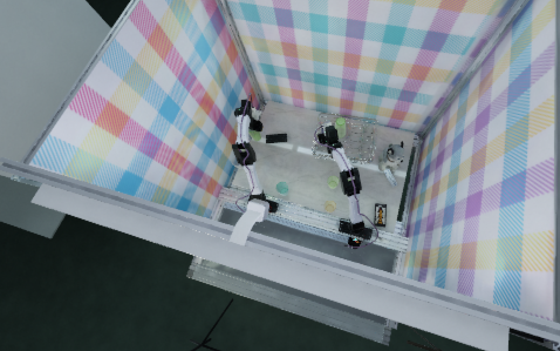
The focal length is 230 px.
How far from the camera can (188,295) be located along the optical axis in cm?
216.9

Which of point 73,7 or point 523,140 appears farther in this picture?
point 73,7

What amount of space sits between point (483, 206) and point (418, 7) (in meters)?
0.80

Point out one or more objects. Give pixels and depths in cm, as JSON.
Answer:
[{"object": "grey plush dog", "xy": [390, 155], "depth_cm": 129.6}]

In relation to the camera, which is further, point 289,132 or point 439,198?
point 289,132

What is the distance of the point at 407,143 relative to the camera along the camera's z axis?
149.3 cm

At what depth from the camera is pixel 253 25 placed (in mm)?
1293

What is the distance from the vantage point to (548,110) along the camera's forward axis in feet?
1.64

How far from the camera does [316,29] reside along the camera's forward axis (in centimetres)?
116.5

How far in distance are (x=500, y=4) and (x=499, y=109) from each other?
39.1 cm

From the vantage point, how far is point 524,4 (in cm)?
72.0

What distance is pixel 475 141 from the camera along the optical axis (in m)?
0.81

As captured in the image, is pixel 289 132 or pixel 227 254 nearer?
pixel 227 254

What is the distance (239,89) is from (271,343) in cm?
198.7

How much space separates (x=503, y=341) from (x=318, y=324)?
1802mm

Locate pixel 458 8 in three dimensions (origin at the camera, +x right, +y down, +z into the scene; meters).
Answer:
(0.681, -0.626, 0.838)

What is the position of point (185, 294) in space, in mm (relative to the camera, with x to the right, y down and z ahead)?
(-837, 1096, 2177)

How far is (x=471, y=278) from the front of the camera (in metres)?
0.60
